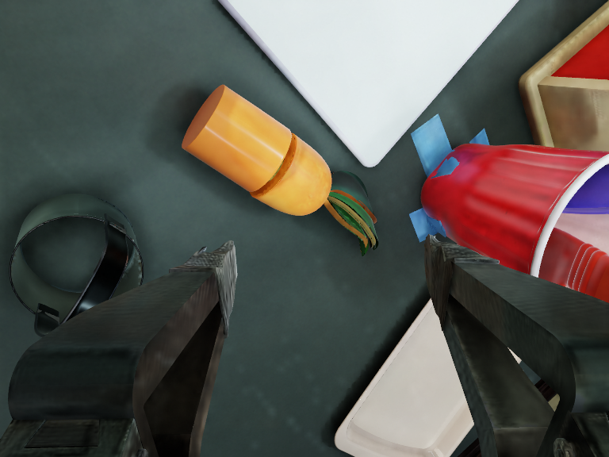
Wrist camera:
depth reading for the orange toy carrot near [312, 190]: 23.0 cm
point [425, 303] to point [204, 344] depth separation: 23.2 cm
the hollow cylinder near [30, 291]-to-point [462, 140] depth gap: 10.5 cm
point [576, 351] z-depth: 7.2 cm
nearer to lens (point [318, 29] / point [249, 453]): point [318, 29]
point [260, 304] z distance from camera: 28.7 cm
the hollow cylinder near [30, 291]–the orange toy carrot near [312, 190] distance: 14.0 cm
